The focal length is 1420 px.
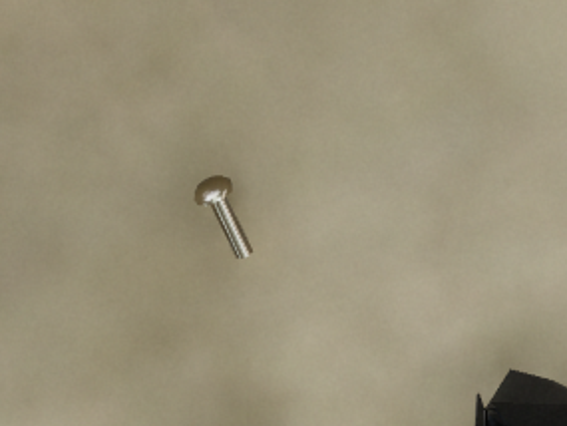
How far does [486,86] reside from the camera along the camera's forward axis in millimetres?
166

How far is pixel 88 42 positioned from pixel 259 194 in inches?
1.08

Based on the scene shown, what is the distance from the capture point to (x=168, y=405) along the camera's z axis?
0.611 feet

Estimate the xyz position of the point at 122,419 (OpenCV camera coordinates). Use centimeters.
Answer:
(-2.1, 2.7, 18.8)

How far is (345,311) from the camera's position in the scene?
179 mm

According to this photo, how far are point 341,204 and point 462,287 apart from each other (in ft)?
0.061

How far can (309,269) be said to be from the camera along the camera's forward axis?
6.97 inches

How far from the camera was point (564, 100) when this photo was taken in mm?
166

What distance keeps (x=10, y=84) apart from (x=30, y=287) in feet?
0.088

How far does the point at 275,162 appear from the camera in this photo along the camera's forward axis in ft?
0.566

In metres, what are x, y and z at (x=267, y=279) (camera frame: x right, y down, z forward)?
(-0.002, 0.008, 0.178)

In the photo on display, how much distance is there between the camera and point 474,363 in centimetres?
18.0

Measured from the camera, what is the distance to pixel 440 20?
164mm
